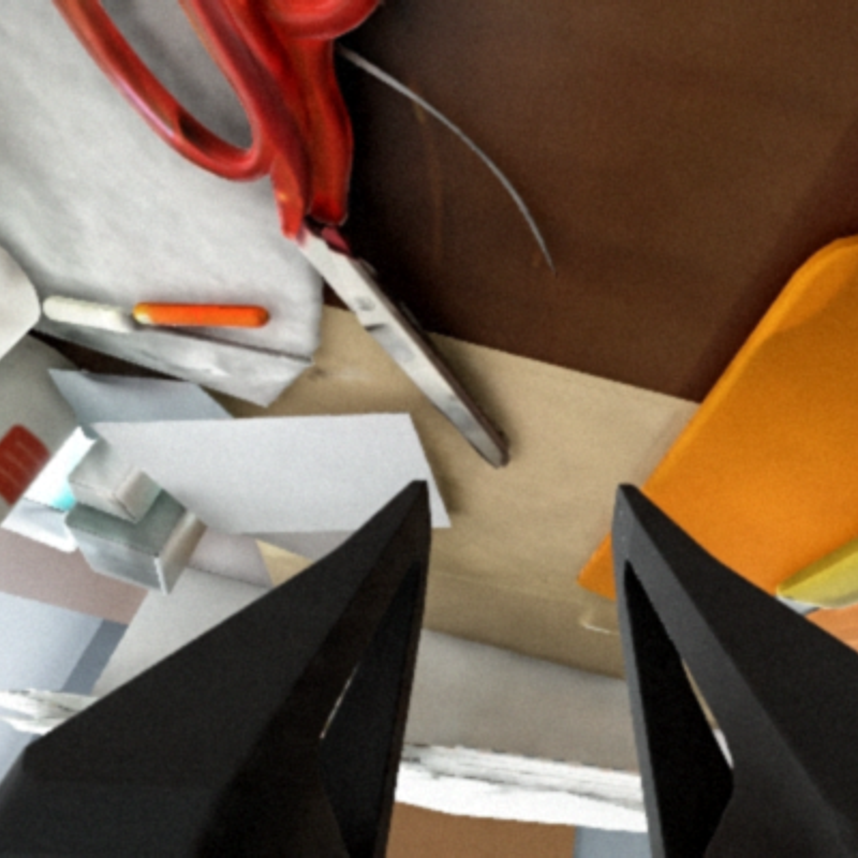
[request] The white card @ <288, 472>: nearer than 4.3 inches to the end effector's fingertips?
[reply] nope
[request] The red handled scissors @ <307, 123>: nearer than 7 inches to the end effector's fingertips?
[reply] yep
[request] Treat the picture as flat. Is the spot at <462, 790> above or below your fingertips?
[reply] below
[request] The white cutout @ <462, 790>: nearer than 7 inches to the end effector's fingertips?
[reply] nope
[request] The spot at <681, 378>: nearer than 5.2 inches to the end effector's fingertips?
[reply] yep
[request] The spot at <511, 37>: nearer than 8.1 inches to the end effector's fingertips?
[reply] yep
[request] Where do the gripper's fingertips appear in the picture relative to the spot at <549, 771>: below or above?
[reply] above
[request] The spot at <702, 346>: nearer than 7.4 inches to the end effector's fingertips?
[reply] yep
